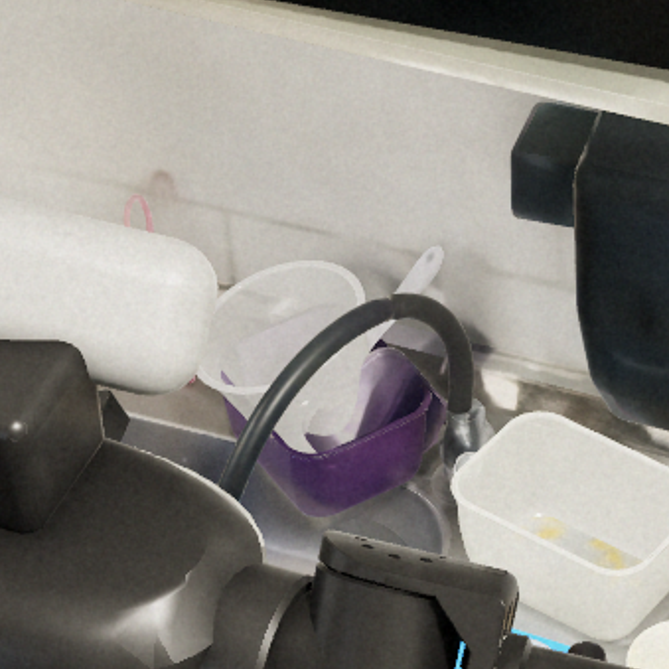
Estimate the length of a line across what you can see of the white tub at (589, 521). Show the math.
Real size ~ 14.4 cm
Edges: (527, 604), (609, 439)
Size in pixels = sqrt((609 - 527)**2 + (604 - 439)**2) = 184 px
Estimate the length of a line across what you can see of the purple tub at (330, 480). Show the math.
Real size ~ 12.7 cm
Edges: (274, 482), (424, 434)
Size in pixels = sqrt((424 - 274)**2 + (482 - 434)**2) = 157 px
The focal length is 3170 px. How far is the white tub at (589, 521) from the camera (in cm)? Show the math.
Depth = focal length * real size / size in pixels = 3170 * 14.4 / 184 = 248.1 cm
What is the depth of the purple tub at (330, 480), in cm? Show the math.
Depth = focal length * real size / size in pixels = 3170 * 12.7 / 157 = 256.4 cm
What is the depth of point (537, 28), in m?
1.924
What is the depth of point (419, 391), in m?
2.531
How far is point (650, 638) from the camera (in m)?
2.301
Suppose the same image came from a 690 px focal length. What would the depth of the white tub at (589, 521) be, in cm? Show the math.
Depth = focal length * real size / size in pixels = 690 * 14.4 / 184 = 54.0 cm
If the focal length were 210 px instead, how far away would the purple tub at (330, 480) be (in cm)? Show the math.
Depth = focal length * real size / size in pixels = 210 * 12.7 / 157 = 17.0 cm
